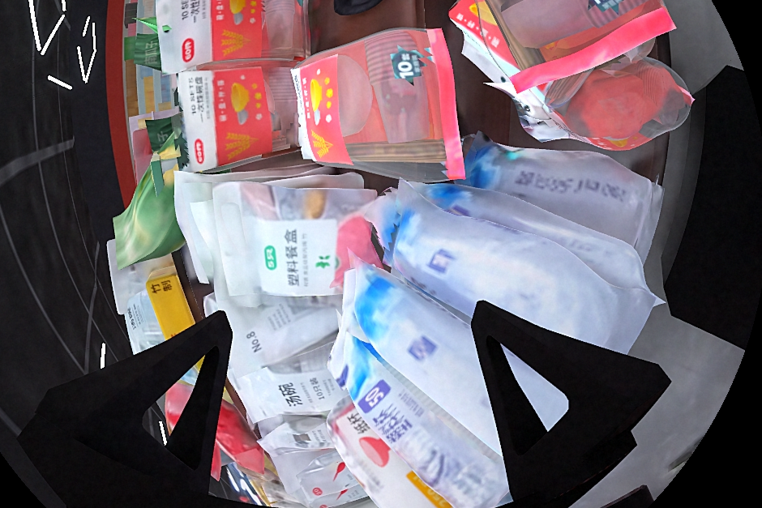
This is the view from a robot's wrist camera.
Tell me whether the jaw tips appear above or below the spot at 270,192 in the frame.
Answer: Below
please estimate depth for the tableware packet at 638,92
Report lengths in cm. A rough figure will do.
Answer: 17 centimeters
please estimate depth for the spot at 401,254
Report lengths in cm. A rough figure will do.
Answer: 26 centimeters
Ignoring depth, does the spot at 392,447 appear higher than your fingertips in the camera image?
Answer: No
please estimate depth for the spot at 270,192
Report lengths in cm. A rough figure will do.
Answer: 33 centimeters
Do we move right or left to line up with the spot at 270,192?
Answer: Left
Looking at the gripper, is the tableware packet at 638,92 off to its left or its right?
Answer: Right
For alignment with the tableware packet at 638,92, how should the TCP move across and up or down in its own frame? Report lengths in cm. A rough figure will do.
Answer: 29 centimeters to the right, then 13 centimeters up
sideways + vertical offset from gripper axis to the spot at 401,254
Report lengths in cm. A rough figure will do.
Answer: 5 centimeters to the right, then 6 centimeters down
